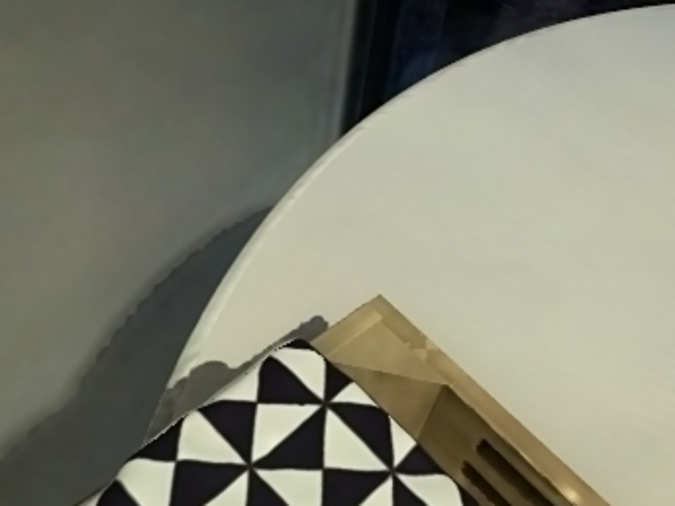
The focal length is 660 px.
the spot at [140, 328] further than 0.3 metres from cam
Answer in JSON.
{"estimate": true}
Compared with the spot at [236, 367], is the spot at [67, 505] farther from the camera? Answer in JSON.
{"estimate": true}
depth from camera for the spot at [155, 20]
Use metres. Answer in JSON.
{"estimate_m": 0.607}
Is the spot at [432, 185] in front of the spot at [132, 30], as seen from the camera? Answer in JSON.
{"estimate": true}
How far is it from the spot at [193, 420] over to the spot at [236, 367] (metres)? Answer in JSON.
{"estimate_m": 0.107}
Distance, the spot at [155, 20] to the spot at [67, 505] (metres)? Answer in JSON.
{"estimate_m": 0.661}
